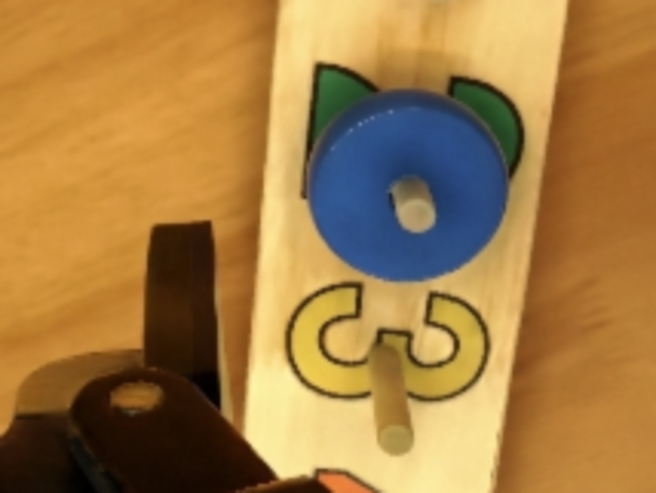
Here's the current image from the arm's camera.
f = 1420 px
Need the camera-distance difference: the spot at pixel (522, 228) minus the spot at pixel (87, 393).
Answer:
17 centimetres
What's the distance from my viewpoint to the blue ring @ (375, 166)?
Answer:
27 centimetres
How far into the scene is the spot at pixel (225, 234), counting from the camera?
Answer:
30 centimetres
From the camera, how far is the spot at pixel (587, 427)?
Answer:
32 centimetres
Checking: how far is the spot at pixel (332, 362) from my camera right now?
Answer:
30 centimetres
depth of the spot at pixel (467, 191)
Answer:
27 centimetres
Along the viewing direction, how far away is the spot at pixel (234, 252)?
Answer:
30 centimetres
